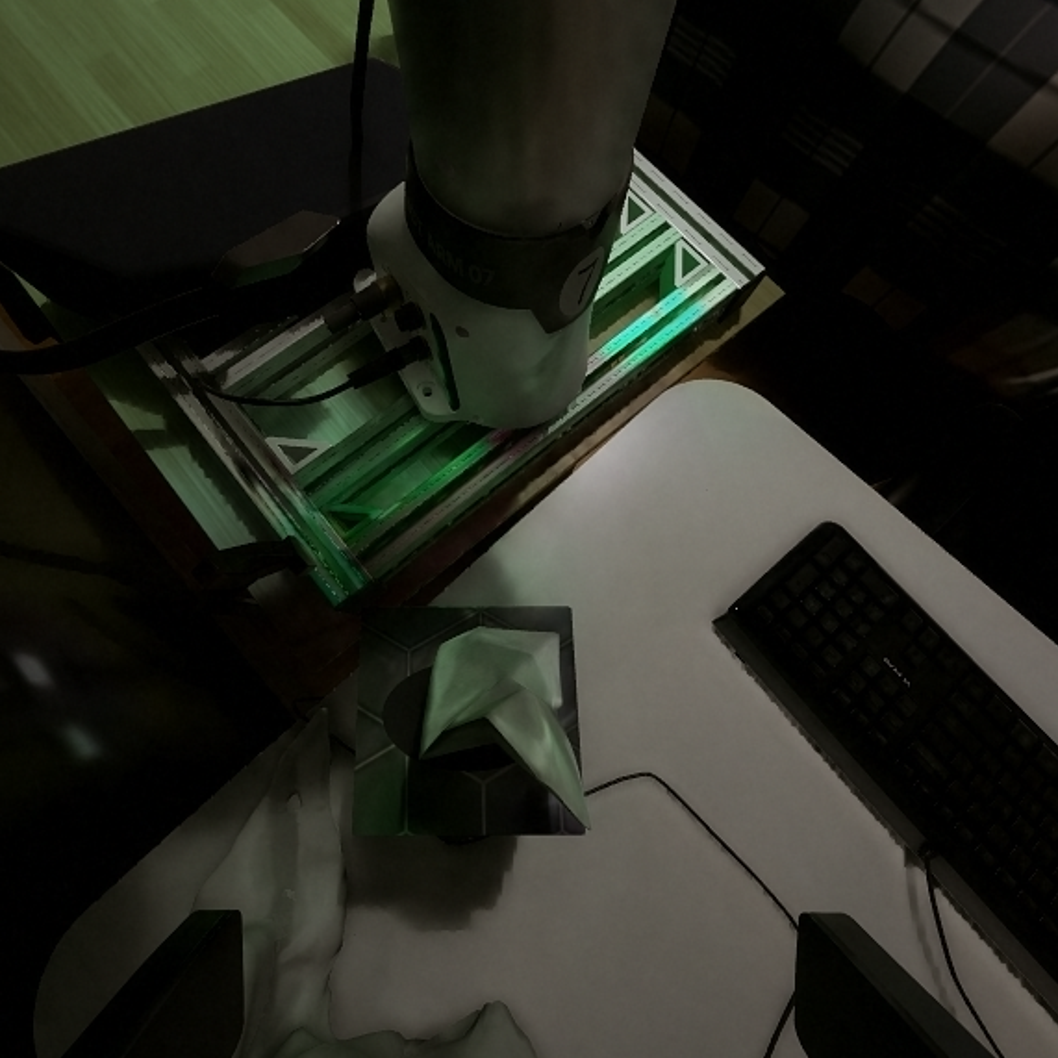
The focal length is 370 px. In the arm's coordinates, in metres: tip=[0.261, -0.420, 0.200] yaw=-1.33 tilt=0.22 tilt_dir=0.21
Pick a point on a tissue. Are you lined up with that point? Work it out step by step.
Tissue: at (495, 679)
Going straight down, the gripper lands at: (499, 740)
Offset right in the image ≈ -0.002 m
Offset up in the image ≈ 0.033 m
Image right, in the arm's axes = (cos(yaw), sin(yaw)) = (cos(-1.33), sin(-1.33)) = (0.238, -0.971)
Image up, in the arm's axes = (-sin(yaw), cos(yaw)) = (0.971, 0.238)
Move = offset right · image right + offset up · image up = -0.002 · (0.238, -0.971) + 0.033 · (0.971, 0.238) = (0.032, 0.010) m
New position = tip + move = (0.261, -0.420) + (0.032, 0.010) = (0.293, -0.410) m
Length of the move = √(0.032² + 0.010²) = 0.034 m
Lined up (within 0.02 m)? 0.034 ≥ 0.02, so no
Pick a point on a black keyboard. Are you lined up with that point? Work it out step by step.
Black keyboard: at (825, 669)
Going straight down, the gripper lands at: (499, 740)
Offset right in the image ≈ 0.268 m
Offset up in the image ≈ 0.027 m
Image right, in the arm's axes = (cos(yaw), sin(yaw)) = (cos(-1.33), sin(-1.33)) = (0.238, -0.971)
Image up, in the arm's axes = (-sin(yaw), cos(yaw)) = (0.971, 0.238)
Move = offset right · image right + offset up · image up = 0.268 · (0.238, -0.971) + 0.027 · (0.971, 0.238) = (0.090, -0.254) m
New position = tip + move = (0.261, -0.420) + (0.090, -0.254) = (0.351, -0.674) m
Length of the move = √(0.090² + (-0.254)²) = 0.269 m
Lined up (within 0.02 m)? 0.269 ≥ 0.02, so no
